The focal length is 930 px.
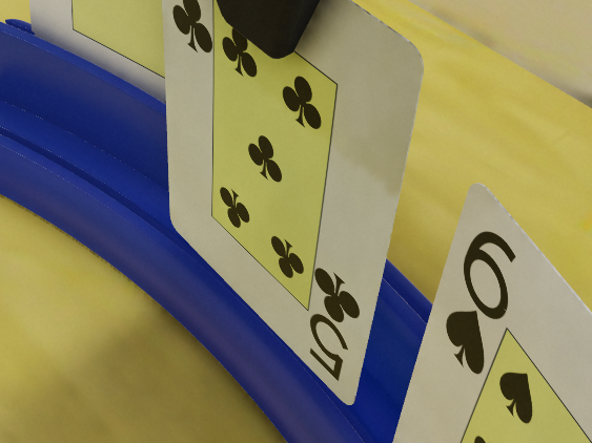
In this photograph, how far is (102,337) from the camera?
0.217 metres

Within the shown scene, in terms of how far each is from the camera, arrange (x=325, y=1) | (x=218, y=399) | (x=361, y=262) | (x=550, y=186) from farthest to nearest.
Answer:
(x=550, y=186) > (x=218, y=399) > (x=361, y=262) > (x=325, y=1)

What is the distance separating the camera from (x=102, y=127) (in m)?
0.237

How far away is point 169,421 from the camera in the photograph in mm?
203

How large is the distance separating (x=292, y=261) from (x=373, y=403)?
0.128 ft

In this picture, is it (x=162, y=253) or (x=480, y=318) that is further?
(x=162, y=253)

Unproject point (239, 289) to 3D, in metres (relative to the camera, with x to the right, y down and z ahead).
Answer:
(-0.012, 0.015, 0.202)

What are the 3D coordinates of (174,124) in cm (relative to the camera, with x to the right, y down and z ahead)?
(-2.5, -2.0, 19.1)

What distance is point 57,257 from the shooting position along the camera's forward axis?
233 millimetres

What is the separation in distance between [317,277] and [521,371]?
0.050 meters

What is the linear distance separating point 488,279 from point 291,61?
0.046m

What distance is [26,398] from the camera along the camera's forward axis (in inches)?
8.07

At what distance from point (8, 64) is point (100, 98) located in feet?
0.104

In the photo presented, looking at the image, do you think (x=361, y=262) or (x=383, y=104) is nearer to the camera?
(x=383, y=104)

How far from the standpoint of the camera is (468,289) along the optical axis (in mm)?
140

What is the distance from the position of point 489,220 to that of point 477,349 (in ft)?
0.075

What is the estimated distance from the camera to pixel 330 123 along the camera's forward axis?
0.480 feet

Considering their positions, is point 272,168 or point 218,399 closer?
point 272,168

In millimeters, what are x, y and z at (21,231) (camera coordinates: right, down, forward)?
(-71, 3, 239)

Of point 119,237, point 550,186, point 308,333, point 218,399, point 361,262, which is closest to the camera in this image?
point 361,262

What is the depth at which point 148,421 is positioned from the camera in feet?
0.666

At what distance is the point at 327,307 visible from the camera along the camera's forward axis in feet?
0.572

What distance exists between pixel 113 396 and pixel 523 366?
0.349ft
